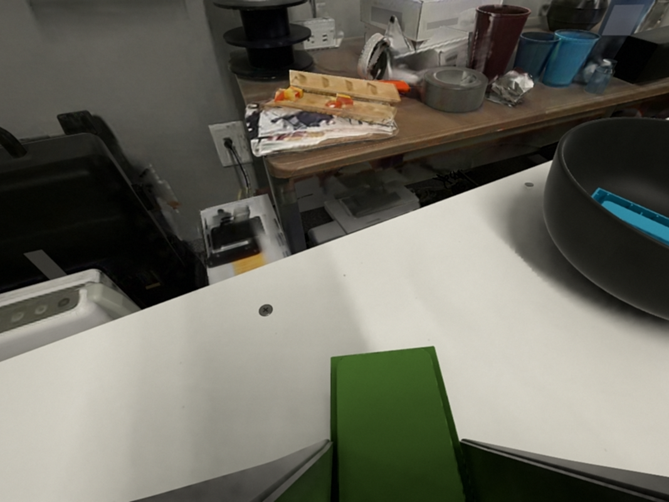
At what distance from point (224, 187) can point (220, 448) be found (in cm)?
111.8

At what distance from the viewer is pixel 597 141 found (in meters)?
0.220

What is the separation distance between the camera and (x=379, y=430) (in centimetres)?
7.0

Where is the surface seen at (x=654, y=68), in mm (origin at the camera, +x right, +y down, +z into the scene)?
(676, -385, 576)

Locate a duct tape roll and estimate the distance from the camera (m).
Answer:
(463, 81), 0.573 m

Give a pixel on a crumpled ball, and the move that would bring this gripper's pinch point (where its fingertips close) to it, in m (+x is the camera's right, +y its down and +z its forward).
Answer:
(506, 88), offset (0.306, -0.353, 0.450)

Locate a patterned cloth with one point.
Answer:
[313, 133]

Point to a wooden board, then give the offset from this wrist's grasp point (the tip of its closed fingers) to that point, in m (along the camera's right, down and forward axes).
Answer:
[377,110], offset (0.059, -0.288, 0.417)

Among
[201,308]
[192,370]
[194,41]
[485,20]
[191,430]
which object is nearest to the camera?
[191,430]

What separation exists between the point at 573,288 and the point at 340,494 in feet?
0.678

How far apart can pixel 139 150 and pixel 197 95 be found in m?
0.254

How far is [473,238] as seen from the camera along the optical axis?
0.744 feet

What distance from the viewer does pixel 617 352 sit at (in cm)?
16.0

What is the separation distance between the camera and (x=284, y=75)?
692 mm

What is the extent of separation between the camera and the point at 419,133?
488 mm

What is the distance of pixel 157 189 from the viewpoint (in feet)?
3.554

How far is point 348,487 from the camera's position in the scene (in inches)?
2.51

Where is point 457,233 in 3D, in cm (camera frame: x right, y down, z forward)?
(9.9, -1.4, 23.1)

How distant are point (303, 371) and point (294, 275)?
2.70 inches

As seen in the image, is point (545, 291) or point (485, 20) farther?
point (485, 20)

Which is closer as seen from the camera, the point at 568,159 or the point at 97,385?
the point at 97,385
